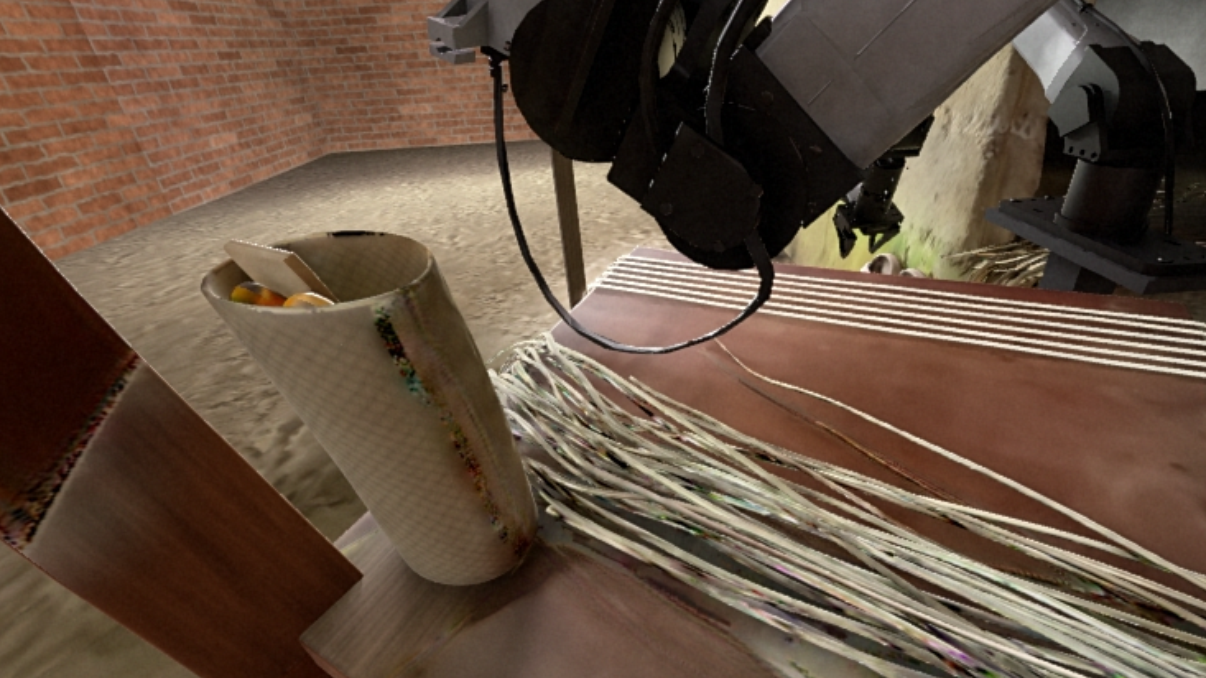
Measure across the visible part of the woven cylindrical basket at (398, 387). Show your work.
Physical span ≈ 15.4 cm
Edge pixels: (290, 237), (527, 550)
Apparent span = √((527 - 290)² + (550 - 237)²) = 393 px
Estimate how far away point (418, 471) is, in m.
0.179
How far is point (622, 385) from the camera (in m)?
0.325
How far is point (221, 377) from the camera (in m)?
1.320
